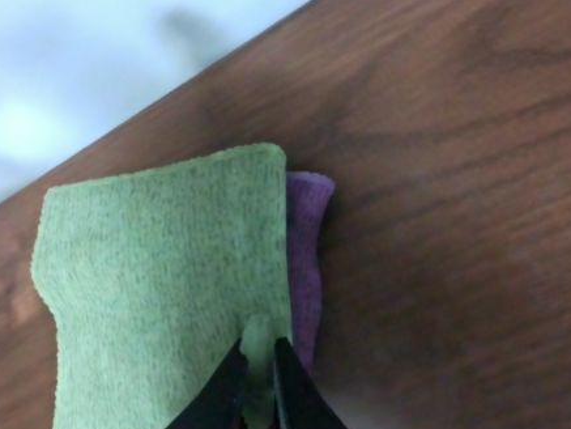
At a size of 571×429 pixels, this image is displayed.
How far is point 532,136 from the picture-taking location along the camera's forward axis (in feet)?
0.389

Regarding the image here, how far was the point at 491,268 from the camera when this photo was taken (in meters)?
0.108

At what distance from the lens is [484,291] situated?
10.6 centimetres

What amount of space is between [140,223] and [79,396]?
3.45 inches

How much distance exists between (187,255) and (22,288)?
0.537 feet

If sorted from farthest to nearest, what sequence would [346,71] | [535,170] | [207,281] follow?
[346,71], [535,170], [207,281]

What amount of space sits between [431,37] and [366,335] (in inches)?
6.16

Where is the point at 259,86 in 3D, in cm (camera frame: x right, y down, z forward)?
(-1.9, -8.2, 15.9)

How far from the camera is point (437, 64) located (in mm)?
137

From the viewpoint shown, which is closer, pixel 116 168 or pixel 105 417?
pixel 105 417

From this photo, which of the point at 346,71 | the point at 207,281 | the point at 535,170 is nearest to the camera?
the point at 207,281

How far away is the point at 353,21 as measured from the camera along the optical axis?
15.7 centimetres

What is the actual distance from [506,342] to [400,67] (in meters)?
0.134

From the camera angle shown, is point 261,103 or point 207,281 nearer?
point 207,281

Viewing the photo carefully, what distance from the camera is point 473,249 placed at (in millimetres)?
111

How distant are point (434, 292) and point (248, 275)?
7.8 cm

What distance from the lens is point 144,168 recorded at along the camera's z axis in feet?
0.531

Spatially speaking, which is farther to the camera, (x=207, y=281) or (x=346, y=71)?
(x=346, y=71)

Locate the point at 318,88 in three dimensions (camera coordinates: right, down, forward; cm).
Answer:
(1.7, -7.4, 14.9)

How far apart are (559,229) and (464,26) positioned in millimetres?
110

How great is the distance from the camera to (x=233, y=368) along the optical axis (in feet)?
0.207

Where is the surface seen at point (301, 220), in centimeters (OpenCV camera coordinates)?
(0.5, 0.3, 11.3)

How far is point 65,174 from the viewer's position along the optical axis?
6.98 inches
